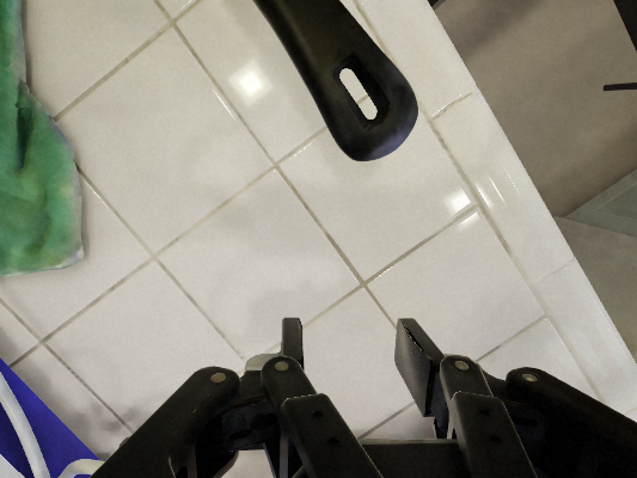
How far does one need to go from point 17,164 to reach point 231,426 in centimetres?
24.9

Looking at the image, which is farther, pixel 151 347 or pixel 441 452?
pixel 151 347

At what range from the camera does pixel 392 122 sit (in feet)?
0.551

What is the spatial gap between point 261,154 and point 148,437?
0.216m

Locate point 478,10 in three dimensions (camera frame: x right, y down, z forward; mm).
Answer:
(445, -638, 1131)

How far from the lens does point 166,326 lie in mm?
300

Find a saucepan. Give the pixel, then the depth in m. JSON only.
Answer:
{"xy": [334, 48], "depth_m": 0.157}

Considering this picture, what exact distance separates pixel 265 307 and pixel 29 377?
7.52 inches

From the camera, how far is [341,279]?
304mm

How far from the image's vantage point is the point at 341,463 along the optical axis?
0.255ft

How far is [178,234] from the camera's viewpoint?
285 millimetres

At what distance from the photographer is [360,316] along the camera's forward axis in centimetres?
31.3

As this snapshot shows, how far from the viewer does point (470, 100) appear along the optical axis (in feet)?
0.921

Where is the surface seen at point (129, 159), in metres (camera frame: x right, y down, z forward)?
(-0.130, -0.055, 0.269)

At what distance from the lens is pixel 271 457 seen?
11.4 cm

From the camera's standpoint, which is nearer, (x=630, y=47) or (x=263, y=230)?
(x=263, y=230)

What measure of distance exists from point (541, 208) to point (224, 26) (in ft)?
0.851

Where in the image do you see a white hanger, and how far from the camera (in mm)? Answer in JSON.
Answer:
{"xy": [14, 408], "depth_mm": 227}

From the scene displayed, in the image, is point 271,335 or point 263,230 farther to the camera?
point 271,335
